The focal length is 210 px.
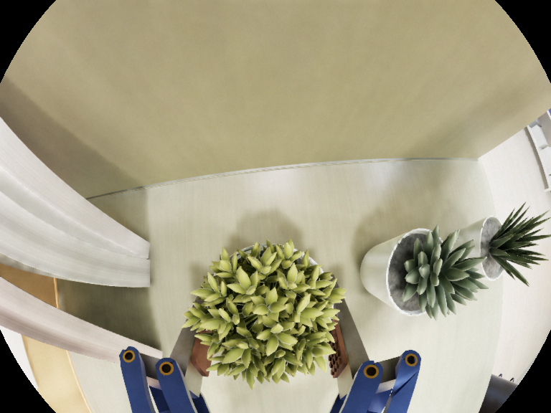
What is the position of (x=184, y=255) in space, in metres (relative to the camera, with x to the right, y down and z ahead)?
(-0.078, 0.042, 0.163)

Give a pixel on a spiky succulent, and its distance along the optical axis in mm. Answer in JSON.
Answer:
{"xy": [494, 242], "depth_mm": 101}

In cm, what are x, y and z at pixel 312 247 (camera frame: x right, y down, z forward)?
(3.0, 3.3, 16.5)

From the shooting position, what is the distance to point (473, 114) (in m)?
0.10

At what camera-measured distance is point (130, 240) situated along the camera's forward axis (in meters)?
0.14

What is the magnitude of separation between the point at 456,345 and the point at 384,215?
0.619 feet

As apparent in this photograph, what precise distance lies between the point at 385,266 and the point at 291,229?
3.21 inches

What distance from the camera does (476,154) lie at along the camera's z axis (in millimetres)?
174

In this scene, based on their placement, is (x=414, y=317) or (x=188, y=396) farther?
(x=414, y=317)

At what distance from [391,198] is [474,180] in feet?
0.50

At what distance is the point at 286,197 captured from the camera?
175mm

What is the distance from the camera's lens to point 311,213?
172 mm

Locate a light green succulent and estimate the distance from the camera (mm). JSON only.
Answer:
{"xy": [289, 315], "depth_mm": 62}

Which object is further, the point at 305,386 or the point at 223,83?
the point at 305,386

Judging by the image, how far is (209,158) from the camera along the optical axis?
15.1 centimetres

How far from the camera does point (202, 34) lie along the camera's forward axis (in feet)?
0.18

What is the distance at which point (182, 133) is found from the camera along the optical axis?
11.4 cm

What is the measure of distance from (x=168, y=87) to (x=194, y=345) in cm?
11.5
